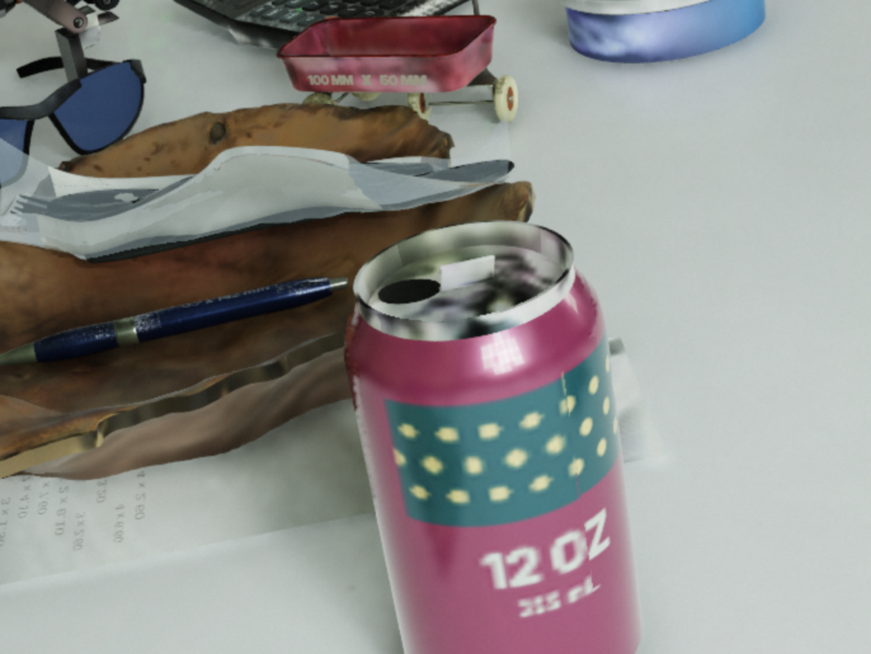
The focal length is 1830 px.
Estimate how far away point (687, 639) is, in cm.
50.4
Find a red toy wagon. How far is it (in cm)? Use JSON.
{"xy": [420, 43], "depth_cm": 87.9}
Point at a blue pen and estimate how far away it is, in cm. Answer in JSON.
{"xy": [128, 334], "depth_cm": 69.6}
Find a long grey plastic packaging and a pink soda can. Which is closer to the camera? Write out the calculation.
Long grey plastic packaging: pixel (55, 224), depth ≈ 72.3 cm
Pink soda can: pixel (478, 419), depth ≈ 43.5 cm
Compare the depths: 43.5 < 72.3
Closer: pink soda can
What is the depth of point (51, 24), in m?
1.142
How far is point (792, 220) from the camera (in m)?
0.706
